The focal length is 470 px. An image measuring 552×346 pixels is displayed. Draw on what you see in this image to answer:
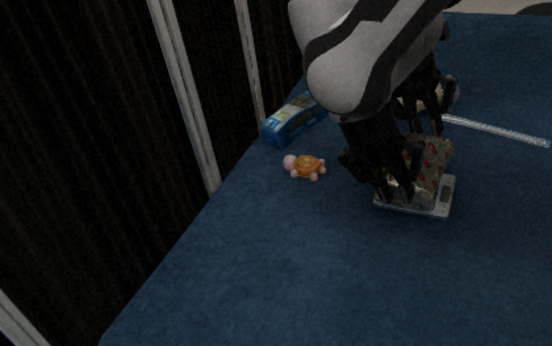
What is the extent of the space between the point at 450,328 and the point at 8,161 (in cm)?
61.3

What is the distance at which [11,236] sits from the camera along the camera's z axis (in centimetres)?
60.4

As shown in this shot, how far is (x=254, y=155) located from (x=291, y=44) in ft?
1.937

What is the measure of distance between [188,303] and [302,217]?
23.9 cm

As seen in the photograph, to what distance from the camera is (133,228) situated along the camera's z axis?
834 mm

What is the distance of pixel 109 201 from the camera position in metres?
0.767

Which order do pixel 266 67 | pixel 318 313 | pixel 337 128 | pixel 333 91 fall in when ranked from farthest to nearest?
1. pixel 266 67
2. pixel 337 128
3. pixel 318 313
4. pixel 333 91

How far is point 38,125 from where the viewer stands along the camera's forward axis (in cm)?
61.5

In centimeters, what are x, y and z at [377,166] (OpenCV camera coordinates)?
(14.9, -1.0, 68.9)

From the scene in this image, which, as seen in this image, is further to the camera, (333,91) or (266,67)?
(266,67)

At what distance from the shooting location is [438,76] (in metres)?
0.756

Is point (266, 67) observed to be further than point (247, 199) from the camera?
Yes

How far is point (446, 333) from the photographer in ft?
2.039

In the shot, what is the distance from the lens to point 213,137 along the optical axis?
1064mm

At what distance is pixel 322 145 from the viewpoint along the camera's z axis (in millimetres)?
951

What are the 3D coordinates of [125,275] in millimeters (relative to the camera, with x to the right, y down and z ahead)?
(-272, 185, 835)

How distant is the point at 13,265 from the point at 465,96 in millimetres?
901
